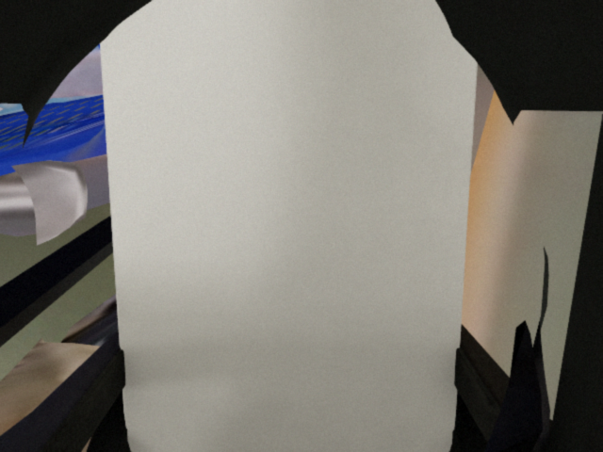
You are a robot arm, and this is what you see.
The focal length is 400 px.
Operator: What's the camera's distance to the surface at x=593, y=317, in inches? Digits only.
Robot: 0.7
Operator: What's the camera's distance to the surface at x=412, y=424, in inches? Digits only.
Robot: 4.0
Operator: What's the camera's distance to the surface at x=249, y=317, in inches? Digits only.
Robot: 3.8
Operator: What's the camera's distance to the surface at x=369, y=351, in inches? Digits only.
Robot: 3.9
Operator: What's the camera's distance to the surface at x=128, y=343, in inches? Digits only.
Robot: 3.9
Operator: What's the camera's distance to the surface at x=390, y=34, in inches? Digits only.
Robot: 3.4
